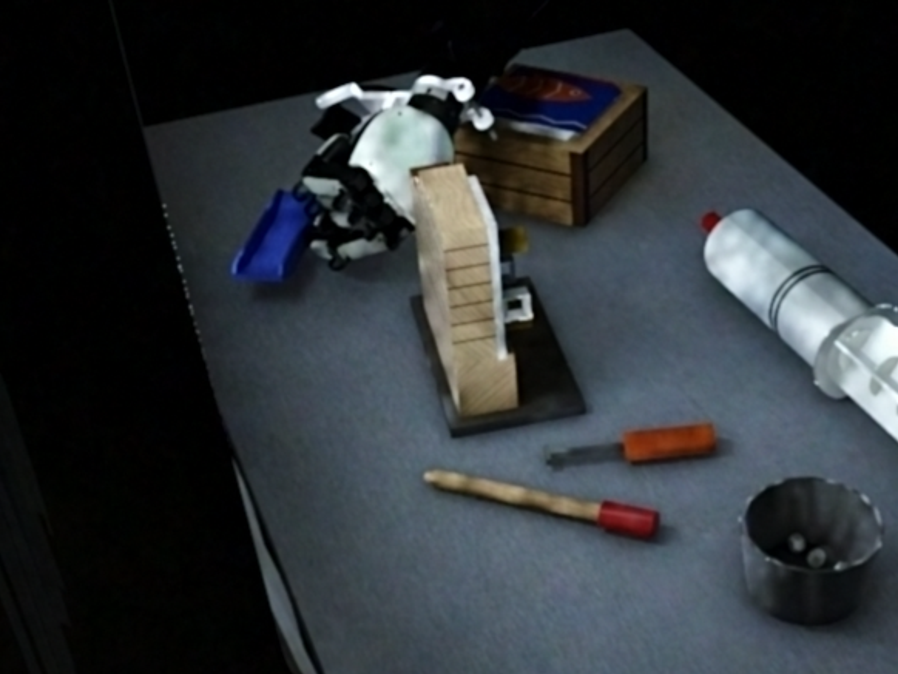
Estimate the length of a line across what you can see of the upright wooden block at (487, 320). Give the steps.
Real span: about 20.9 cm
Opposite edges: (439, 163), (520, 425)
Apparent span = sqrt((520 - 439)^2 + (425 - 163)^2) = 274 px
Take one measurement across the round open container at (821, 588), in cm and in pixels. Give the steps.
Real span: about 10.2 cm
Opposite edges: (811, 476), (811, 625)
Apparent span = 625 - 476 = 149 px
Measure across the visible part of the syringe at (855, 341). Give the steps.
Real span: about 8.2 cm
Opposite edges: (816, 381), (892, 305)
Apparent span = sqrt((892 - 816)^2 + (381 - 305)^2) = 107 px
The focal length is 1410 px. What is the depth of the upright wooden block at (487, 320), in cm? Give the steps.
Distance = focal length * real span / apparent span = 1410 * 20.9 / 274 = 107.6 cm
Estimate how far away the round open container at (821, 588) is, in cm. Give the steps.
Distance = focal length * real span / apparent span = 1410 * 10.2 / 149 = 96.5 cm
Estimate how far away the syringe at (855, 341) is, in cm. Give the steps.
Distance = focal length * real span / apparent span = 1410 * 8.2 / 107 = 108.1 cm
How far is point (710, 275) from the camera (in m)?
1.26
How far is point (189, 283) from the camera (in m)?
1.28
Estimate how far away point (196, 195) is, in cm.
141.2
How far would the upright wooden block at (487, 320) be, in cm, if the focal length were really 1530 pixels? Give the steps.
Distance = focal length * real span / apparent span = 1530 * 20.9 / 274 = 116.7 cm
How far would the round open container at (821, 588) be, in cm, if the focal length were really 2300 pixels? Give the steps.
Distance = focal length * real span / apparent span = 2300 * 10.2 / 149 = 157.4 cm
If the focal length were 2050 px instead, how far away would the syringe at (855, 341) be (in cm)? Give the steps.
Distance = focal length * real span / apparent span = 2050 * 8.2 / 107 = 157.1 cm
